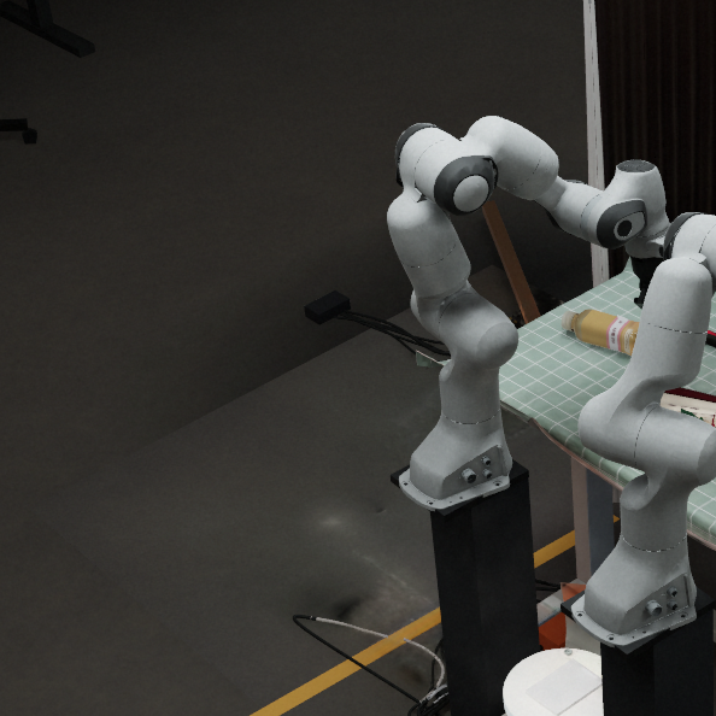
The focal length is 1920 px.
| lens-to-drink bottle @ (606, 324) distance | 13.0ft |
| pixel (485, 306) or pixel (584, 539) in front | Pixel (485, 306) |
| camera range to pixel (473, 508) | 11.9ft |
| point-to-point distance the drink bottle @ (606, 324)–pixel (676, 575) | 2.8ft |
